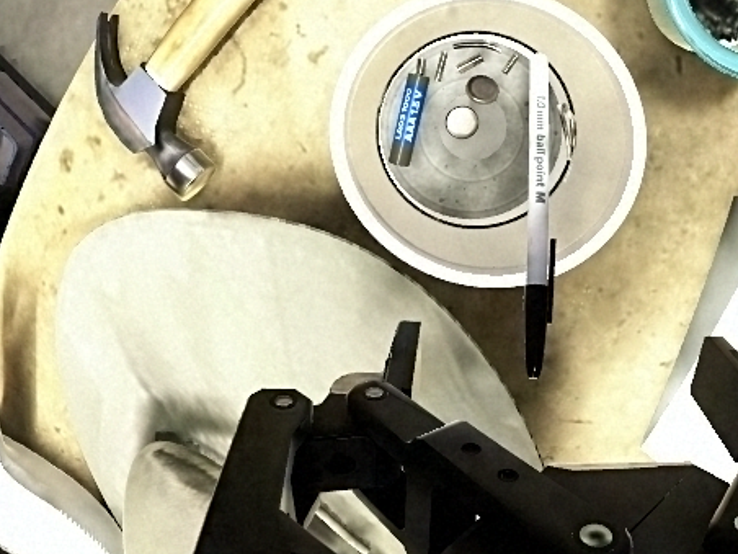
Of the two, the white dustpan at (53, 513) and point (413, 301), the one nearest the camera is point (413, 301).
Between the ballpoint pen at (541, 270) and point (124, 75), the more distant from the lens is point (124, 75).
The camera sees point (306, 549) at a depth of 7.4cm.
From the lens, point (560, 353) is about 29.0cm away.
